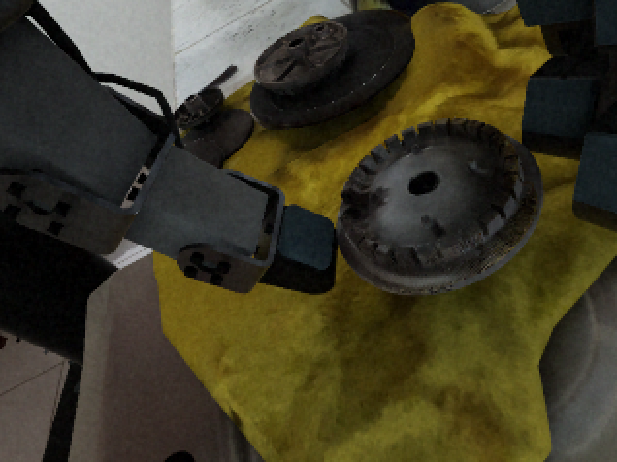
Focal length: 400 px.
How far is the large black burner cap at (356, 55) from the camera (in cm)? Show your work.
Physical size ≈ 12.6 cm
Edges: (271, 126), (407, 14)
Size in the image = sqrt((407 - 271)^2 + (126 - 14)^2) = 176 px
Distance = focal length * physical size / size in the image = 400 * 12.6 / 176 = 28.6 cm
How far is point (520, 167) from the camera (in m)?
0.122
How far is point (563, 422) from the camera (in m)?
0.127
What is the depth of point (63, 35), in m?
0.107
